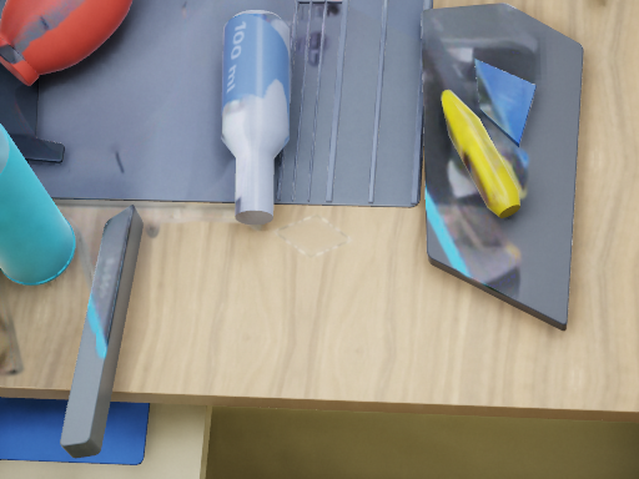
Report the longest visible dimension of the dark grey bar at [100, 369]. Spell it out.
thirteen centimetres
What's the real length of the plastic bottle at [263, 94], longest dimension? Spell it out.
twelve centimetres
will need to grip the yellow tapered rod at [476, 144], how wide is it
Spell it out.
two centimetres
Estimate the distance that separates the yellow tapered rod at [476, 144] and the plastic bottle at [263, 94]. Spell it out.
eleven centimetres
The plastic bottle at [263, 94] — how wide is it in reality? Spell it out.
four centimetres
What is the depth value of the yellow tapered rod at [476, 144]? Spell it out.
ninety-one centimetres
